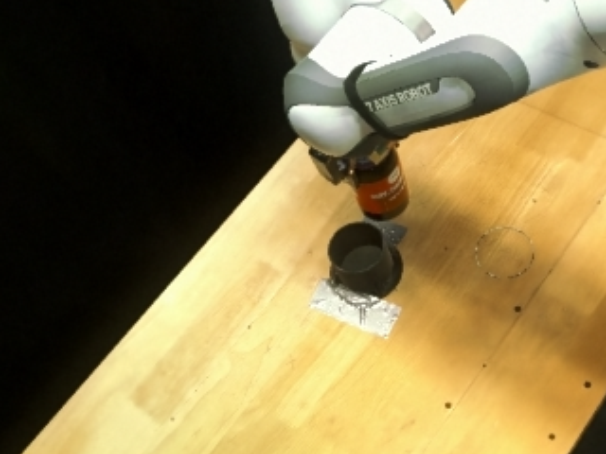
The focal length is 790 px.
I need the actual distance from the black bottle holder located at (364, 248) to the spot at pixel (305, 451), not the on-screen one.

29.4 cm.

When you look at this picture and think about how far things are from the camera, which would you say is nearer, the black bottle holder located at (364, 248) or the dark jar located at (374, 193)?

The dark jar.

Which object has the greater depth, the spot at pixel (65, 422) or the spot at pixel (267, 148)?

The spot at pixel (267, 148).

